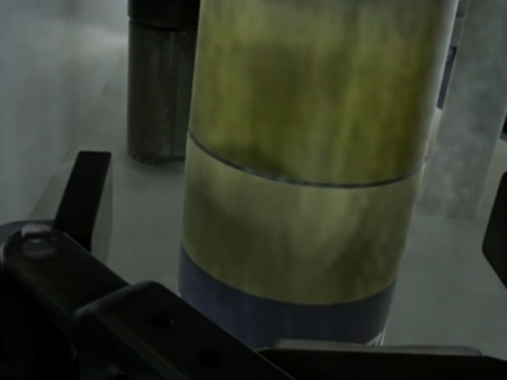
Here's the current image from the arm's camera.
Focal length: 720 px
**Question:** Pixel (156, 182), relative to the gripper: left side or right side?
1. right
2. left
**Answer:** 2

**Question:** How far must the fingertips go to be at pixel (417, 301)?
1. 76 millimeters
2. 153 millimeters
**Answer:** 2

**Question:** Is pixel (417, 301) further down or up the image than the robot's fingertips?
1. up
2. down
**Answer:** 2

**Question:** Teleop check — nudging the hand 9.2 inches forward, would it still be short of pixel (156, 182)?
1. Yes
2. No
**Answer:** 2

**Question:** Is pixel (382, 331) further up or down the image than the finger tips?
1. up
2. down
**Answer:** 2

